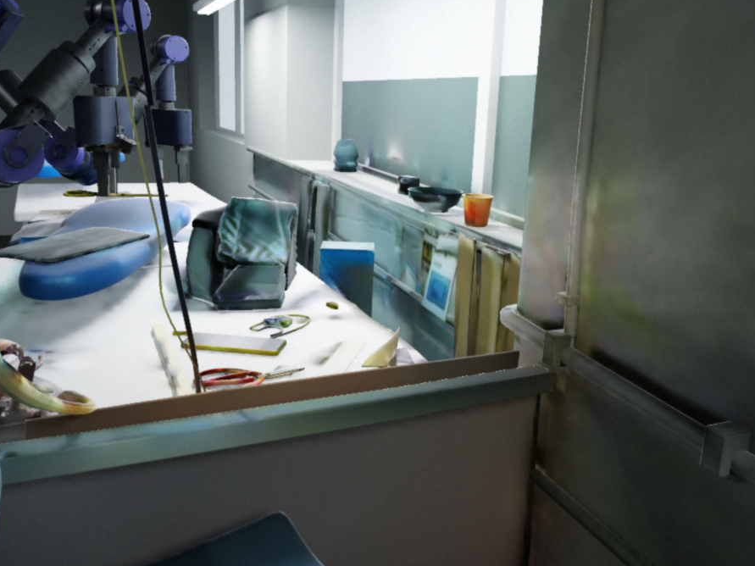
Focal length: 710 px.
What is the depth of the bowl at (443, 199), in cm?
182.8
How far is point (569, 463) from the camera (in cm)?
99.8
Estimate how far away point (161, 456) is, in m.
0.745
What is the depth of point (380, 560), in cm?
95.3
